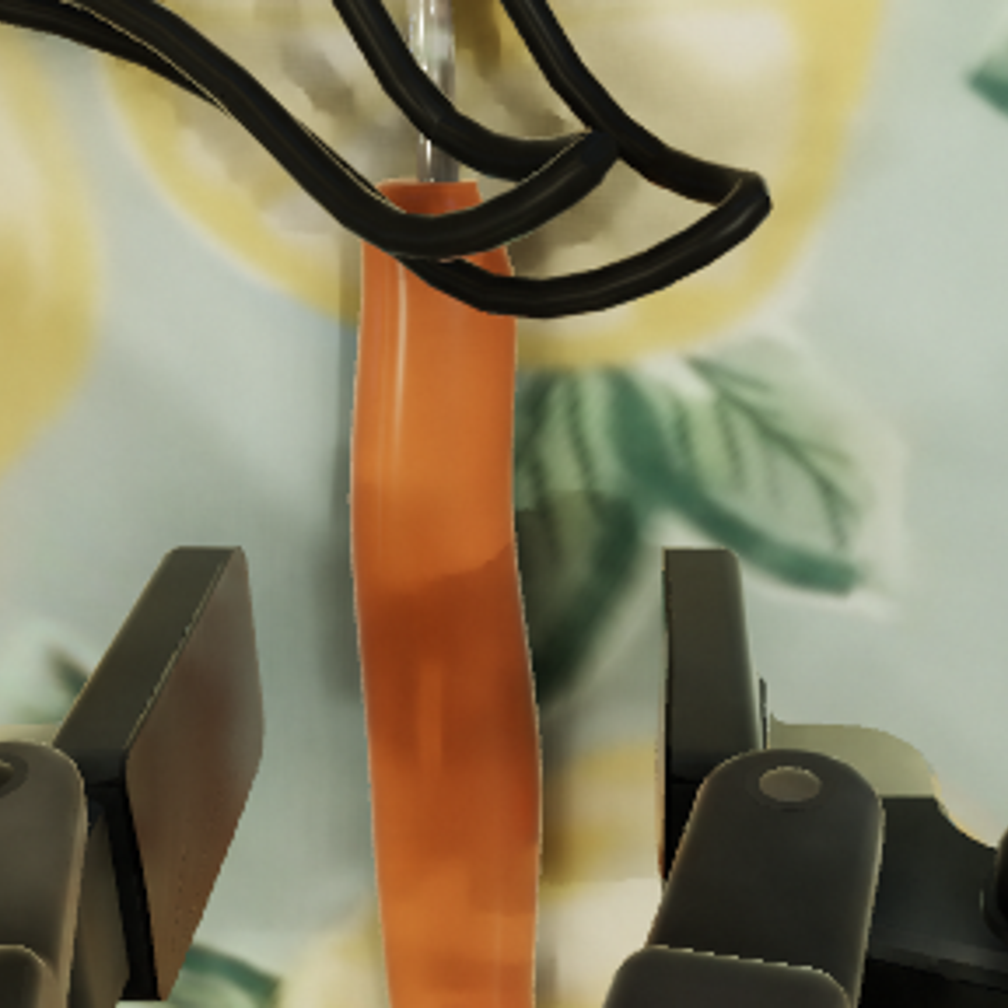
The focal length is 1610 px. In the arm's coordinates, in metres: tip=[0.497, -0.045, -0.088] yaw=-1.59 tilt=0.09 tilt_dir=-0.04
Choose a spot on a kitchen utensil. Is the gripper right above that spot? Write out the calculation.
Kitchen utensil: pixel (421, 411)
Going straight down, the gripper lands at: (468, 611)
Gap right in the picture ≈ -0.004 m
Gap up in the picture ≈ 0.021 m
Picture right, in the arm's axes = (cos(yaw), sin(yaw)) = (cos(-1.59), sin(-1.59)) = (-0.019, -1.000)
Picture up, in the arm's axes = (-sin(yaw), cos(yaw)) = (1.000, -0.019)
Move = gap right × picture right + gap up × picture up = -0.004 × (-0.019, -1.000) + 0.021 × (1.000, -0.019) = (0.021, 0.004) m
Goal = tip + move = (0.497, -0.045) + (0.021, 0.004) = (0.518, -0.041) m
Distance to move = √(0.021² + 0.004²) = 0.021 m
Lined up (within 0.02 m)? 0.021 ≥ 0.02, so no
